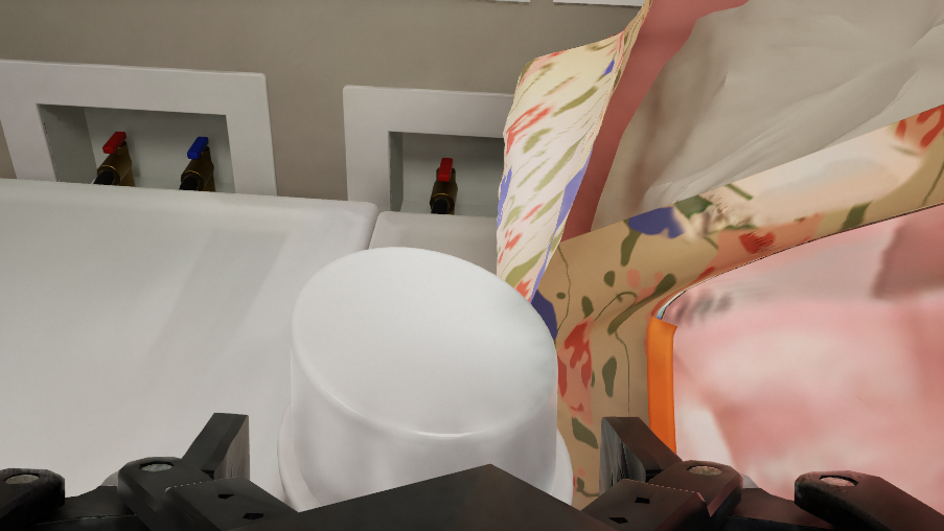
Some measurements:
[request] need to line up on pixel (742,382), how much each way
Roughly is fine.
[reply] right by 8 cm, up by 1 cm
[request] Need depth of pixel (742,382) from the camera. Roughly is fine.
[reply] ~25 cm
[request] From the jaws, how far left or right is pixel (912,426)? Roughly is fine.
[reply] right by 12 cm
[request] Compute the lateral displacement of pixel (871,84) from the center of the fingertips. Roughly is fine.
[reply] right by 15 cm
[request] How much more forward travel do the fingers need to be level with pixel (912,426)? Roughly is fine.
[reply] ~3 cm
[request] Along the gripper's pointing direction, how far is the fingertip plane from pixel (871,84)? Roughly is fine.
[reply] ~13 cm
